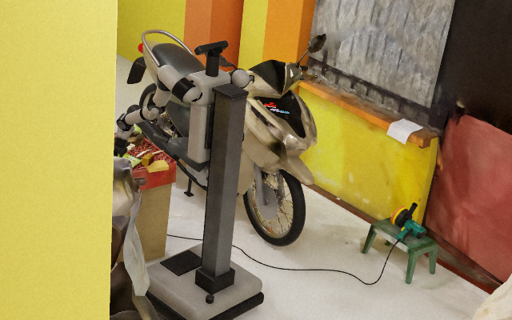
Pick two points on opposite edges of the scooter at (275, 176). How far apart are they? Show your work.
True span ≈ 106.2 cm
Opposite edges: (270, 243), (284, 62)
Apparent span = √((284 - 270)² + (243 - 62)²) = 182 px
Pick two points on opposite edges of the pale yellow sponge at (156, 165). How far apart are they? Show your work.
True span ≈ 11.2 cm
Opposite edges: (145, 167), (167, 164)
Apparent span = √((167 - 145)² + (167 - 164)²) = 22 px
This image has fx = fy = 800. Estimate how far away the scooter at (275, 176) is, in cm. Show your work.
Distance from the camera = focal length · true span / apparent span = 800 · 106.2 / 182 = 466.8 cm
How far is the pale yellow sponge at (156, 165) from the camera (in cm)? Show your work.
Distance from the camera = focal length · true span / apparent span = 800 · 11.2 / 22 = 407.3 cm
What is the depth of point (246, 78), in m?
3.607
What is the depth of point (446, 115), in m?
4.588
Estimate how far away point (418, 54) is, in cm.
462.2
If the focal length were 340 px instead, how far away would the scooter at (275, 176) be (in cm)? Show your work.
Distance from the camera = focal length · true span / apparent span = 340 · 106.2 / 182 = 198.4 cm
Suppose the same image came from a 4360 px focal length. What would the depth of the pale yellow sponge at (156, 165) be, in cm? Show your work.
Distance from the camera = focal length · true span / apparent span = 4360 · 11.2 / 22 = 2219.6 cm
